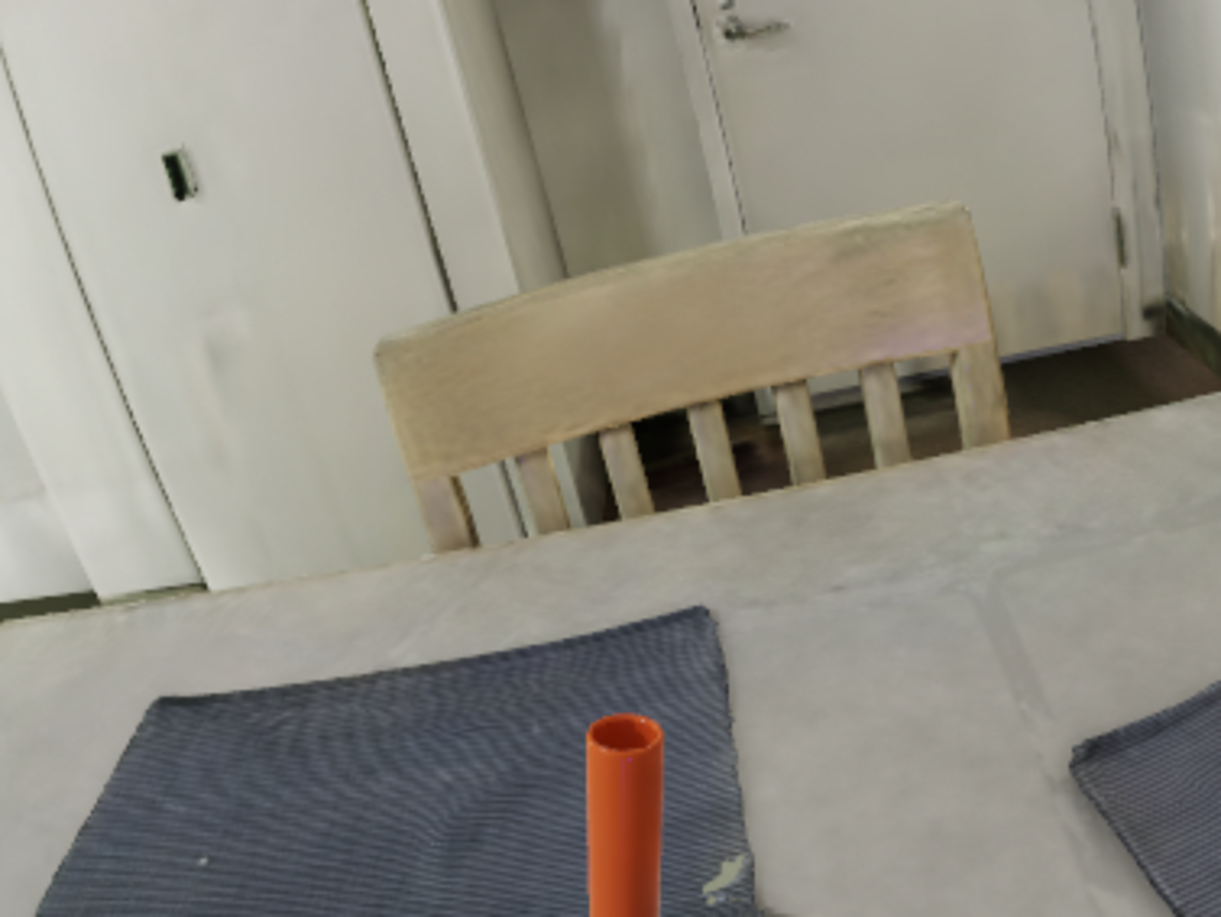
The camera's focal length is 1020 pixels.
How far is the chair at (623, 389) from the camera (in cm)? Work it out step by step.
Physical span ≈ 41.0 cm
Edges: (395, 435), (990, 316)
Apparent span = √((990 − 395)² + (435 − 316)²) = 607 px
Depth = focal length × physical span / apparent span = 1020 × 41.0 / 607 = 68.9 cm
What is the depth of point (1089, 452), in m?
0.546
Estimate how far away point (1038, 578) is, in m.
0.459
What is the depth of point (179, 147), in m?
1.774
